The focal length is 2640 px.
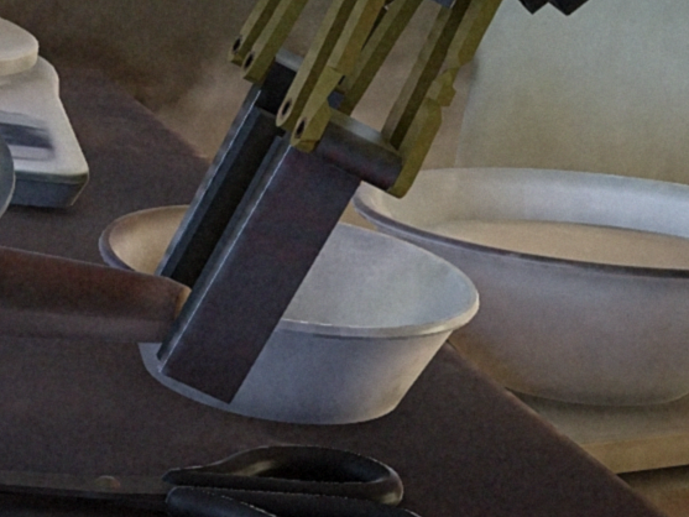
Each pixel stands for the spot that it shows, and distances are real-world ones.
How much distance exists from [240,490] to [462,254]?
0.319 m

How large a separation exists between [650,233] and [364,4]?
0.536 m

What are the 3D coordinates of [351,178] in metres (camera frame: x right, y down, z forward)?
(0.002, -0.020, 0.676)

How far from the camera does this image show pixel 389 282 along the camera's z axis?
87.4 centimetres

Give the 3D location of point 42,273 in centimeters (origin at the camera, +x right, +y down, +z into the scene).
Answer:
(-8.1, 0.4, 70.7)

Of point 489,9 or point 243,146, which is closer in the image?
point 489,9

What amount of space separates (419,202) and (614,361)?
148 millimetres

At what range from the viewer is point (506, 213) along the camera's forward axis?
1172mm

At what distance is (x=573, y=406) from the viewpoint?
3.471 ft

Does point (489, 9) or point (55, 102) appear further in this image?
point (55, 102)

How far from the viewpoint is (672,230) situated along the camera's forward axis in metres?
1.169

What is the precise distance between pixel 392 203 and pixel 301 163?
453mm

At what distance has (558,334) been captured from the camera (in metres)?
1.024

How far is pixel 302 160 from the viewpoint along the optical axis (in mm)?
672

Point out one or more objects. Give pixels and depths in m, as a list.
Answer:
- scissors (368, 507): 0.723 m

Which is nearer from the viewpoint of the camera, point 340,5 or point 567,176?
point 340,5

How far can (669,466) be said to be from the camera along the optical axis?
3.429ft

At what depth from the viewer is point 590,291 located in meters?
1.005
